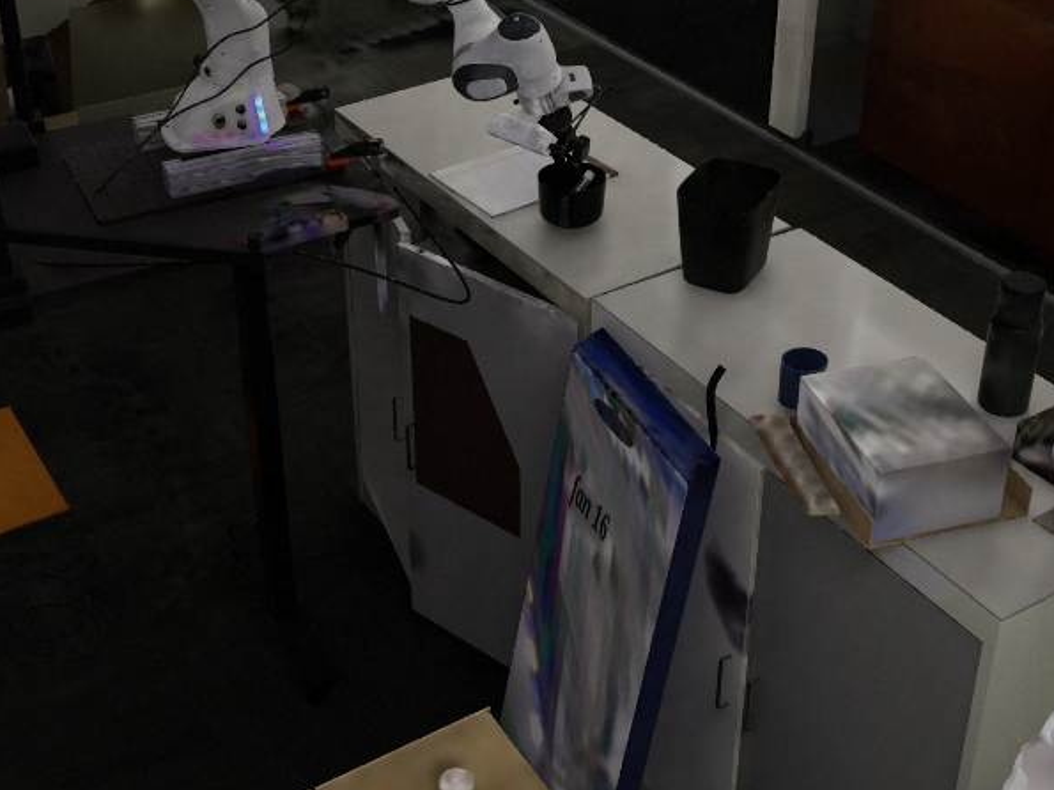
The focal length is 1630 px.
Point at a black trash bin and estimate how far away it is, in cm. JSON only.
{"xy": [730, 254], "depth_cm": 272.5}
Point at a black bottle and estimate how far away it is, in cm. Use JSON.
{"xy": [1003, 340], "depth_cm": 239.5}
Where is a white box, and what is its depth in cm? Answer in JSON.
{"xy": [914, 415], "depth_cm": 225.5}
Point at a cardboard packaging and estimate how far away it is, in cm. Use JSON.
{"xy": [796, 463], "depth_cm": 230.9}
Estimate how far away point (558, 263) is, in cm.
288.2
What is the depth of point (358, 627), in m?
3.587
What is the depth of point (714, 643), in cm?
271.4
